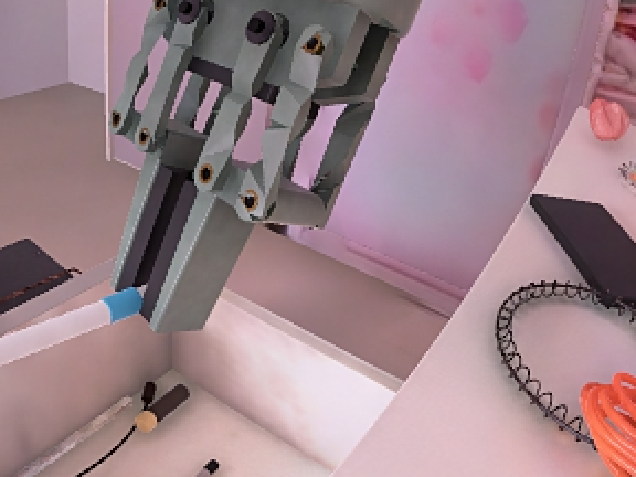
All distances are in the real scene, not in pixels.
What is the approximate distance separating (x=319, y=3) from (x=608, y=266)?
0.283 meters

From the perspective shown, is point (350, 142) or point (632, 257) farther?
point (632, 257)

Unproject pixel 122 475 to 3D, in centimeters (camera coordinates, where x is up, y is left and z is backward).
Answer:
(-15.4, 12.1, -31.7)

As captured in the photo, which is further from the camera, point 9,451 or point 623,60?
point 623,60

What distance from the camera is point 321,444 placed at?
0.348 metres

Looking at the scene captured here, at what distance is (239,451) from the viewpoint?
354 mm

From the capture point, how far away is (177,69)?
0.556ft

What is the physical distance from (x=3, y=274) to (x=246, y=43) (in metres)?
0.837

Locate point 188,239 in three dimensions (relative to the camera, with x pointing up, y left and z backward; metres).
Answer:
(0.000, 0.040, -0.168)

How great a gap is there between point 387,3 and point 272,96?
4.1cm

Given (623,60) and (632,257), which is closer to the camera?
(632,257)

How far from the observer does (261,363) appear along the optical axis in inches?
13.74

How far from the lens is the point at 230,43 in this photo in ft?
0.531

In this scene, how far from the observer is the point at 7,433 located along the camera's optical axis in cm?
27.7

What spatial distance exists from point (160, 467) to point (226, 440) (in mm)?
50

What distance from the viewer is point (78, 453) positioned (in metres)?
0.323

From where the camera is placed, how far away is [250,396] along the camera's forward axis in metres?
0.369
